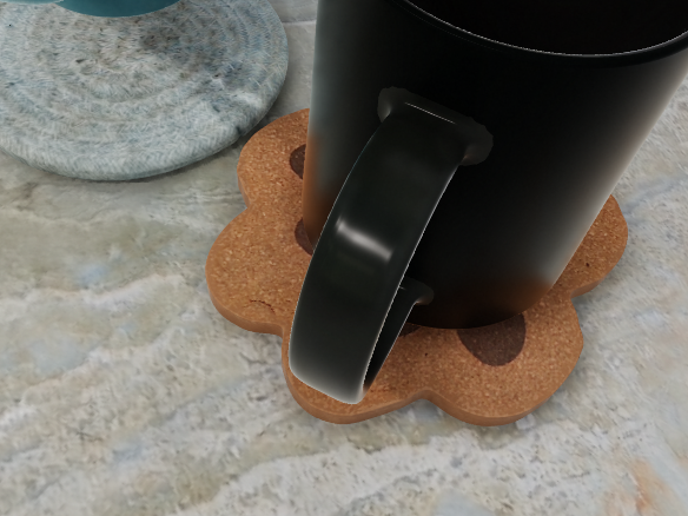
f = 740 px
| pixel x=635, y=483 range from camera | 19 cm |
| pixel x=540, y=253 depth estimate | 17 cm |
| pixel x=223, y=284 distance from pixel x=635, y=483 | 12 cm |
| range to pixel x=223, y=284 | 20 cm |
